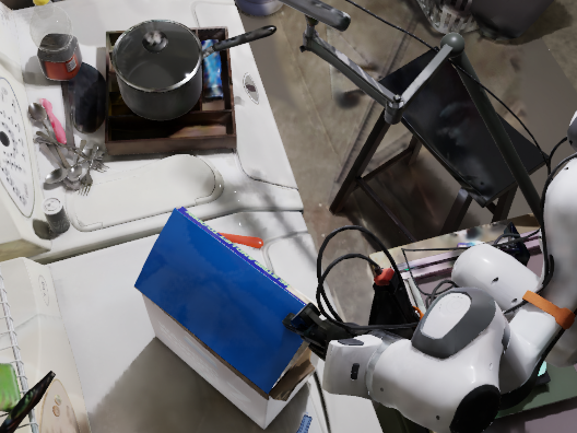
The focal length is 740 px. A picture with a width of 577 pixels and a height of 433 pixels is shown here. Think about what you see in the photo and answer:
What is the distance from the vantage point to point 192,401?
1.425 metres

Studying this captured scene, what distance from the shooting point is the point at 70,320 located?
58.52 inches

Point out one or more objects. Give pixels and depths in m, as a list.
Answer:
- large box (248, 359): 1.161 m

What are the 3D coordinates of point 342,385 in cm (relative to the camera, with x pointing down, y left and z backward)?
(20.8, -6.7, -91.4)

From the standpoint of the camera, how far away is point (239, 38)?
1583 millimetres

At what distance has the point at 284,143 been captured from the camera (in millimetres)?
2749

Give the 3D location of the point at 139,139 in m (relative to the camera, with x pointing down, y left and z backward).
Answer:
(-0.168, 0.326, -1.613)

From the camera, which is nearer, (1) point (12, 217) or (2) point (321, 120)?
(1) point (12, 217)

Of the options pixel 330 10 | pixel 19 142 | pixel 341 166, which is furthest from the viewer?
pixel 341 166

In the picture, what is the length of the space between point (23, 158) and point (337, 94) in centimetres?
151.3

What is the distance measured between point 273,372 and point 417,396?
339 millimetres

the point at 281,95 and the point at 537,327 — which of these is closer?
the point at 537,327

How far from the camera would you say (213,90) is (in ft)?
5.632

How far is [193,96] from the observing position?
1.615m

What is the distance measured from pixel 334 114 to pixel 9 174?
153.1 centimetres

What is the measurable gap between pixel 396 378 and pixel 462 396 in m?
0.090

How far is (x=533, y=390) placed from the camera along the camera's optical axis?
1563 mm

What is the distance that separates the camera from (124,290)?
1.521 m
